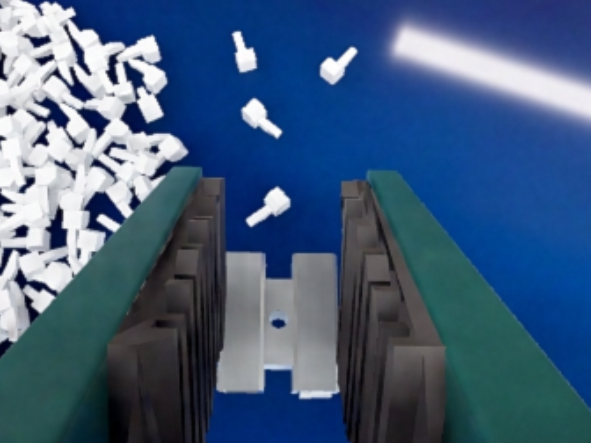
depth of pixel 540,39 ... 16.1cm
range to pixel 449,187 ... 14.6cm
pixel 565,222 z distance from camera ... 14.3cm
